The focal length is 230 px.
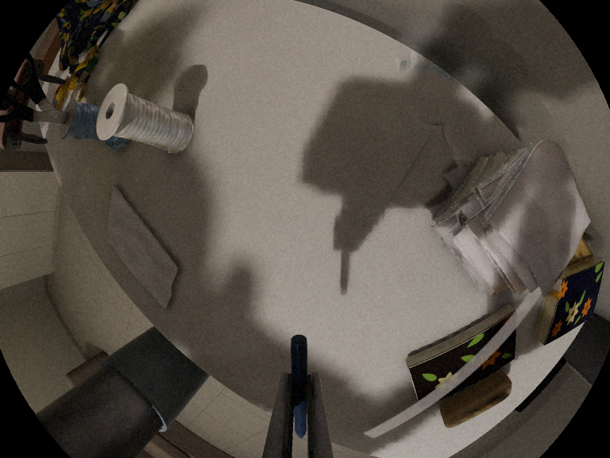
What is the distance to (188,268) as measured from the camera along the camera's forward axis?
0.25m

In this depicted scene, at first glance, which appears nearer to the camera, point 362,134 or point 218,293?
point 362,134

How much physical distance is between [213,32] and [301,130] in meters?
0.21

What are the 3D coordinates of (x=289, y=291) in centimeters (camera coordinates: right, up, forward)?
(-1.6, -6.5, 22.9)

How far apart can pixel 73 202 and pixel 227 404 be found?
1630mm

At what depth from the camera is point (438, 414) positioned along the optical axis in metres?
0.22

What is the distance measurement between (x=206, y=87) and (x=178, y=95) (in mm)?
46

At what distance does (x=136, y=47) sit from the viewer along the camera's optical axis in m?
0.23

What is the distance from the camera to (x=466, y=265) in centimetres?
17.8

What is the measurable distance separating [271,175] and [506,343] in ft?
1.14

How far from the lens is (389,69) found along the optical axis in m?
0.18

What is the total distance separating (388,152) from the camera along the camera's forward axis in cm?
19.5

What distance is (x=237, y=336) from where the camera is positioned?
0.25 metres

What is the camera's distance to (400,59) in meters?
0.18

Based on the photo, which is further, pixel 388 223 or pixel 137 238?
pixel 137 238

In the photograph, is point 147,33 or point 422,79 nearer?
point 422,79

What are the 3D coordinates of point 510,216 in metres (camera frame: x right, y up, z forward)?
(0.148, 0.009, 0.115)
